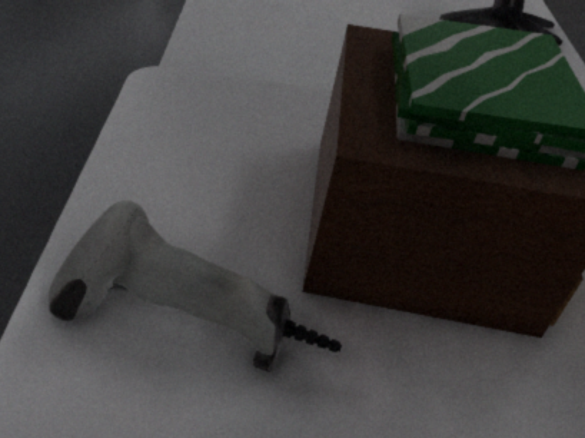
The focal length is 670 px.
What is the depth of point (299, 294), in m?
0.502
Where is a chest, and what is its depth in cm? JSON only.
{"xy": [429, 229], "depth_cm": 44.4}
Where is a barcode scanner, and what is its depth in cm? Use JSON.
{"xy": [77, 285], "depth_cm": 42.7}
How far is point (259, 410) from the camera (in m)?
0.421
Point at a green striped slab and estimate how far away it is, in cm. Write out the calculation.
Pixel: (501, 76)
Endpoints: (403, 63), (583, 89)
Size in pixels = sqrt((583 - 403)^2 + (89 - 63)^2) = 182 px
Real size ≈ 12.3 cm
Distance = focal length * real size / size in pixels = 670 * 12.3 / 182 = 45.3 cm
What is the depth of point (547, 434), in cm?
42.4
